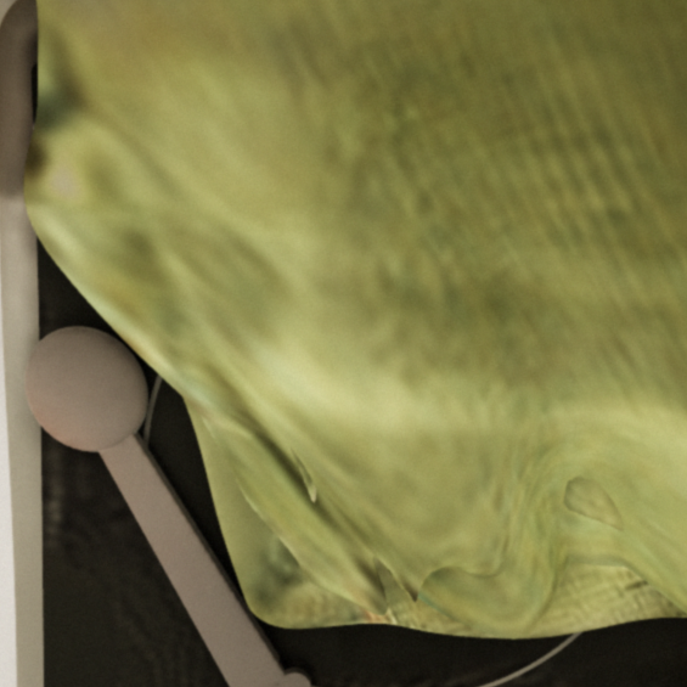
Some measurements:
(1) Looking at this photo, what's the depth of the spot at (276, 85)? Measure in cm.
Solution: 12.9
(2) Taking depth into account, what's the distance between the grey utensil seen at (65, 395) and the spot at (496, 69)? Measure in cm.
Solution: 10.1
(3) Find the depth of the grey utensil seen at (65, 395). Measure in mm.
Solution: 147
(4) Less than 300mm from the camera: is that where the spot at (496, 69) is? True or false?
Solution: true
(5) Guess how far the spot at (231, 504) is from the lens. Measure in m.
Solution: 0.154
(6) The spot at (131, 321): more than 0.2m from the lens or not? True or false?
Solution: false
